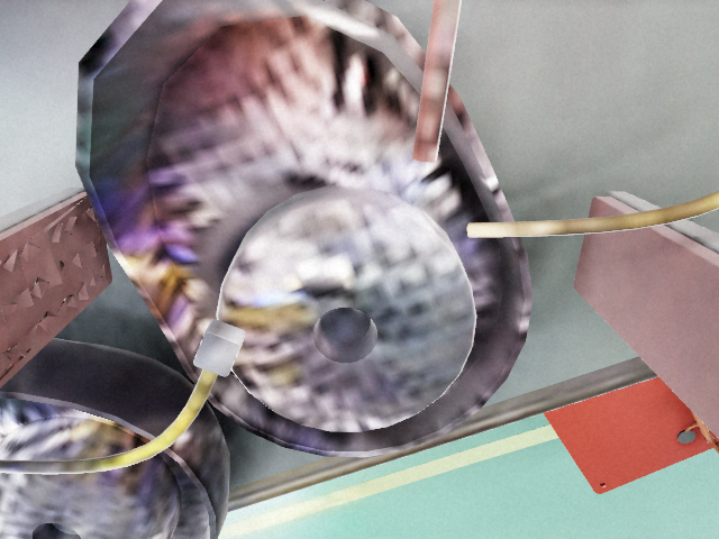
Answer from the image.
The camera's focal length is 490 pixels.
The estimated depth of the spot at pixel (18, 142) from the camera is 10.6 centimeters.
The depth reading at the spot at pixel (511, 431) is 115.5 centimeters.
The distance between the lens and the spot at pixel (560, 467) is 120.1 centimeters.
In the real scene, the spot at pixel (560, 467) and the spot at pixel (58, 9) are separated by 134.2 centimeters, point to point.
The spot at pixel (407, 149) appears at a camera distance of 8.3 centimeters.
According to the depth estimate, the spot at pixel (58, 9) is 9.6 centimeters from the camera.
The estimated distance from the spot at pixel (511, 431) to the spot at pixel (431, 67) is 121.6 centimeters.
